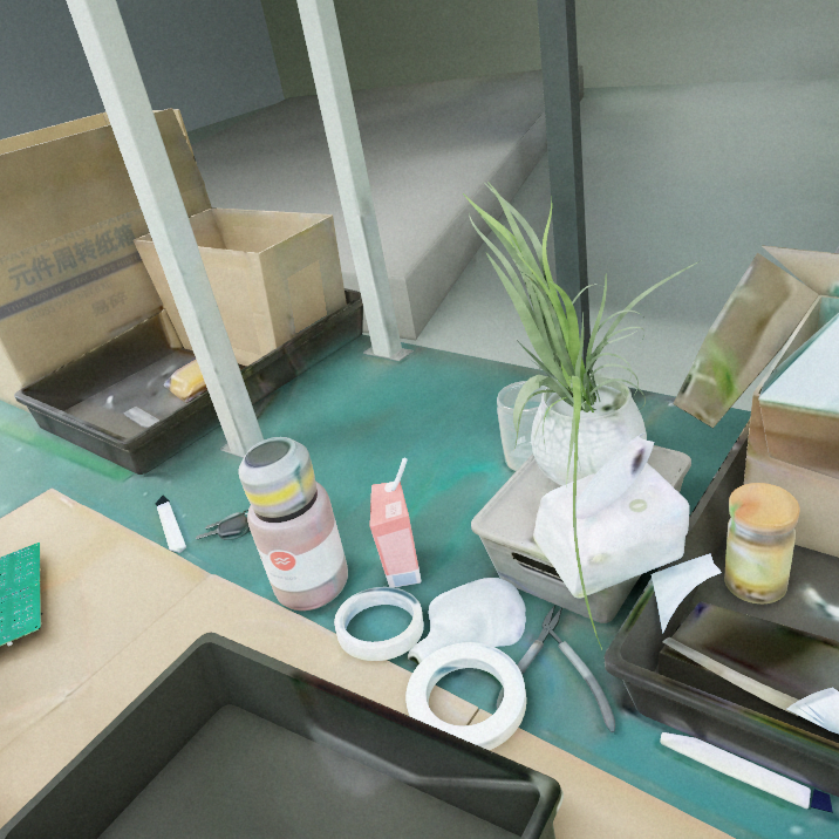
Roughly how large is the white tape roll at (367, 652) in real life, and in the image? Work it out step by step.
Real size ≈ 9.5 cm
Opposite edges: (335, 623), (423, 623)
Apparent size = 423 - 335 = 88 px
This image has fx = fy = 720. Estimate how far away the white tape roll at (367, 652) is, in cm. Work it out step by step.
Depth = focal length · real size / apparent size = 720 · 9.5 / 88 = 77.7 cm
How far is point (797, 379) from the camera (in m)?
0.720
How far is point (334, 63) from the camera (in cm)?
110.3
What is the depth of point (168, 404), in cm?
131.4
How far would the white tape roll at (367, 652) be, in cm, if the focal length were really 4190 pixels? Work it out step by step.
Depth = focal length · real size / apparent size = 4190 · 9.5 / 88 = 452.3 cm
